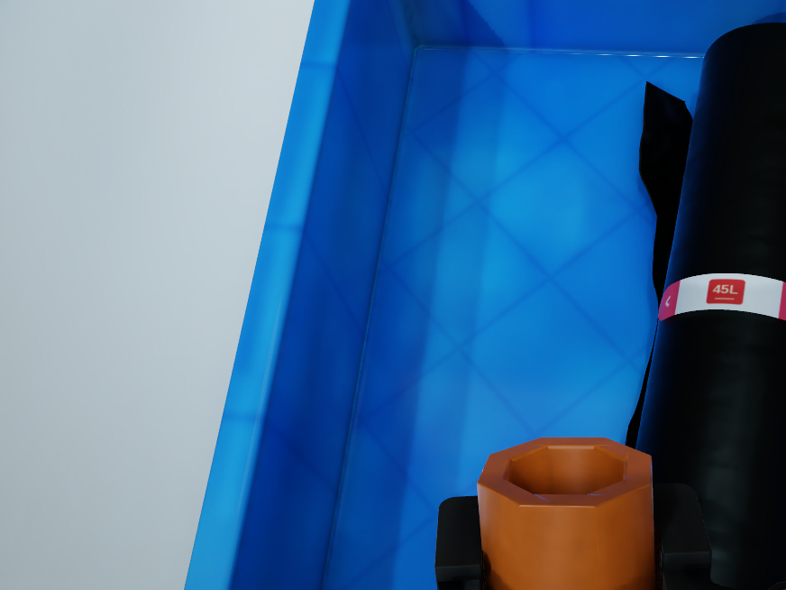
The left-right offset of the black roll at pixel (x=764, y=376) with respect to the end effector is 5 cm to the right.
The depth of the black roll is 23 cm.
